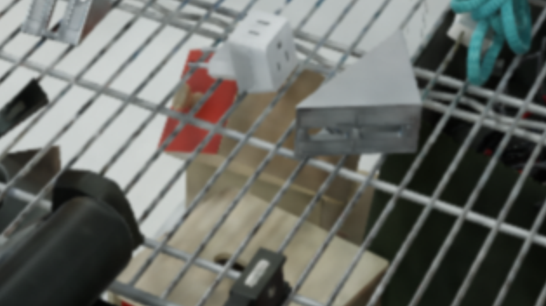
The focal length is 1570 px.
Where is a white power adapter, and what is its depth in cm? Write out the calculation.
Location: (259, 65)
Opposite edges: (231, 33), (274, 91)
Size in the image = √((274 - 231)² + (91 - 33)²) = 72 px
True size ≈ 4.5 cm
Depth = focal length · true size / size in the image = 1570 · 4.5 / 72 = 98.1 cm
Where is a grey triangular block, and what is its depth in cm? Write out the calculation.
Location: (348, 126)
Opposite edges: (311, 95), (418, 90)
Size in the image = √((418 - 311)² + (95 - 90)²) = 107 px
True size ≈ 6.4 cm
Depth = focal length · true size / size in the image = 1570 · 6.4 / 107 = 93.9 cm
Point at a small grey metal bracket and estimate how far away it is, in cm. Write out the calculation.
Location: (77, 9)
Opposite edges: (31, 0), (99, 23)
Size in the image = √((99 - 31)² + (23 - 0)²) = 72 px
True size ≈ 4.6 cm
Depth = focal length · true size / size in the image = 1570 · 4.6 / 72 = 100.3 cm
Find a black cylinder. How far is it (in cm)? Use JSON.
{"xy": [93, 254], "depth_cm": 74.7}
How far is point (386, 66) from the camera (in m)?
0.948
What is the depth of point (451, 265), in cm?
111.6
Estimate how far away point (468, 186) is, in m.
1.076
